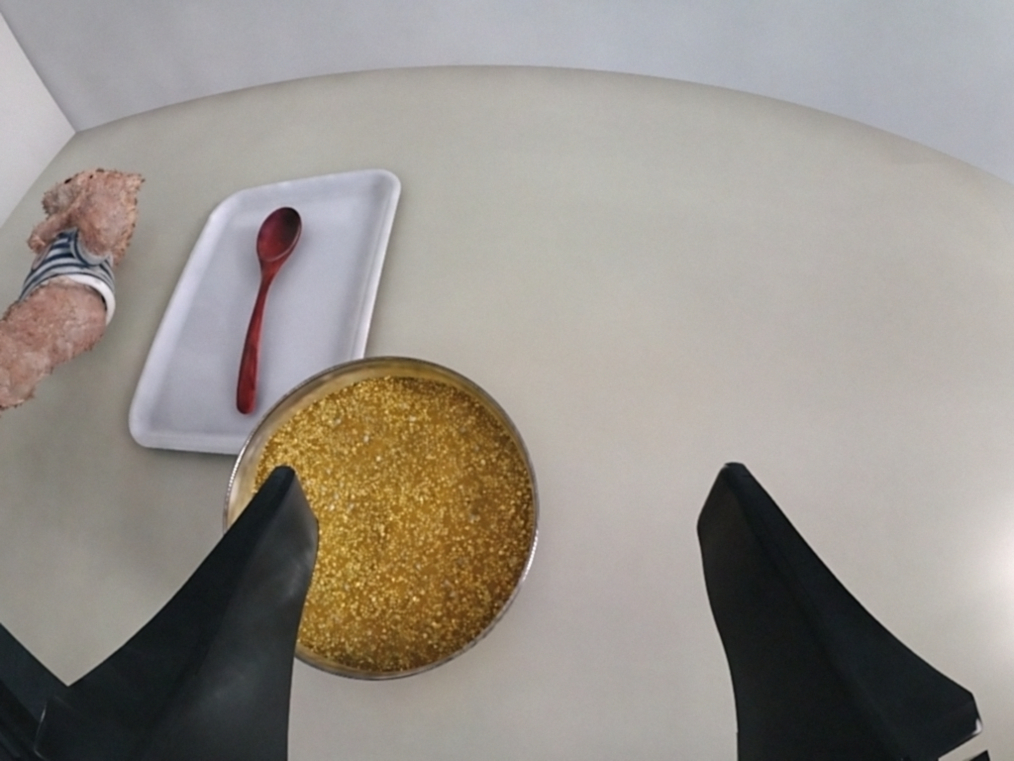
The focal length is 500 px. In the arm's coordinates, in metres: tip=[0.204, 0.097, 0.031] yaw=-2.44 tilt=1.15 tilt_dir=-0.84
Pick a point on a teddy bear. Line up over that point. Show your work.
Teddy bear: at (71, 326)
Spot straight below the gripper: (526, 563)
Error right in the image: about -0.352 m
Error up in the image: about 0.144 m
Image right, in the arm's axes = (cos(yaw), sin(yaw)) = (cos(-2.44), sin(-2.44)) = (-0.764, -0.645)
Image up, in the arm's axes = (-sin(yaw), cos(yaw)) = (0.645, -0.764)
Move = error right * image right + error up * image up = -0.352 * (-0.764, -0.645) + 0.144 * (0.645, -0.764) = (0.362, 0.117) m
Target = tip + move = (0.204, 0.097) + (0.362, 0.117) = (0.566, 0.214) m
Distance to move = sqrt(0.362^2 + 0.117^2) = 0.380 m
Already lined up (within 0.02 m)? 0.380 >= 0.02, so no
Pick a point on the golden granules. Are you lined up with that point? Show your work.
Golden granules: at (478, 538)
Spot straight below the gripper: (526, 563)
Error right in the image: about -0.021 m
Error up in the image: about 0.011 m
Image right, in the arm's axes = (cos(yaw), sin(yaw)) = (cos(-2.44), sin(-2.44)) = (-0.764, -0.645)
Image up, in the arm's axes = (-sin(yaw), cos(yaw)) = (0.645, -0.764)
Move = error right * image right + error up * image up = -0.021 * (-0.764, -0.645) + 0.011 * (0.645, -0.764) = (0.023, 0.005) m
Target = tip + move = (0.204, 0.097) + (0.023, 0.005) = (0.227, 0.102) m
Distance to move = sqrt(0.023^2 + 0.005^2) = 0.024 m
Lined up (within 0.02 m)? 0.024 >= 0.02, so no
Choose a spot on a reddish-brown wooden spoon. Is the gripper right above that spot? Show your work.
Reddish-brown wooden spoon: at (279, 228)
Spot straight below the gripper: (526, 563)
Error right in the image: about -0.202 m
Error up in the image: about 0.260 m
Image right, in the arm's axes = (cos(yaw), sin(yaw)) = (cos(-2.44), sin(-2.44)) = (-0.764, -0.645)
Image up, in the arm's axes = (-sin(yaw), cos(yaw)) = (0.645, -0.764)
Move = error right * image right + error up * image up = -0.202 * (-0.764, -0.645) + 0.260 * (0.645, -0.764) = (0.322, -0.068) m
Target = tip + move = (0.204, 0.097) + (0.322, -0.068) = (0.526, 0.029) m
Distance to move = sqrt(0.322^2 + (-0.068)^2) = 0.329 m
Lined up (within 0.02 m)? 0.329 >= 0.02, so no
